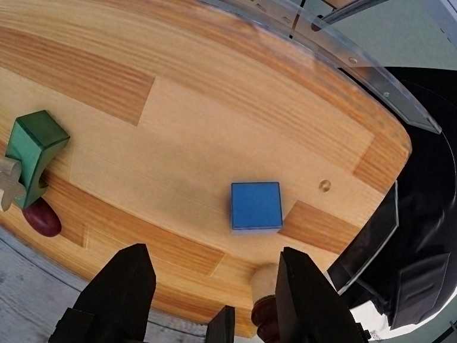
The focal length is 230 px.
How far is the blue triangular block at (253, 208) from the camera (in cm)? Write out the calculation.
Physical size ≈ 2.9 cm
Endpoints: (231, 209), (281, 208)
Size in the image = √((281 - 231)² + (209 - 208)²) = 50 px
Distance from the camera = focal length · physical size / size in the image = 230 · 2.9 / 50 = 13.3 cm
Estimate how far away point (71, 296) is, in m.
0.156
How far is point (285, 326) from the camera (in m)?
0.064
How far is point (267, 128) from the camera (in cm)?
12.5
